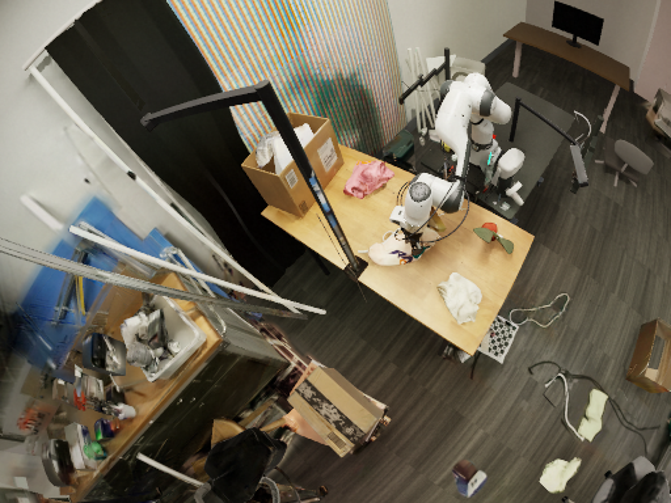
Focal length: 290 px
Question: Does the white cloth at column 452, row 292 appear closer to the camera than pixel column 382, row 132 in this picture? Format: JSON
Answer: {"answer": true}

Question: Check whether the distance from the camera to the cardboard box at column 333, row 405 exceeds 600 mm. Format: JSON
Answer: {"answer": true}

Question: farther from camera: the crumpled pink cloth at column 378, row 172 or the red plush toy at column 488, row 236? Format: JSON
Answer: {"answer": "crumpled pink cloth"}

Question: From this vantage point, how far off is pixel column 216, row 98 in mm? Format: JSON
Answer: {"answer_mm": 539}

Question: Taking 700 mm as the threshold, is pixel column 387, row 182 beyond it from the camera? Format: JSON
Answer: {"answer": true}

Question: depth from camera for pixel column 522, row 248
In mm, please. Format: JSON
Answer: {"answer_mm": 1061}

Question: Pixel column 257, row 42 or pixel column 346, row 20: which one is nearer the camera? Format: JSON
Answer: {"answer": "pixel column 257, row 42"}

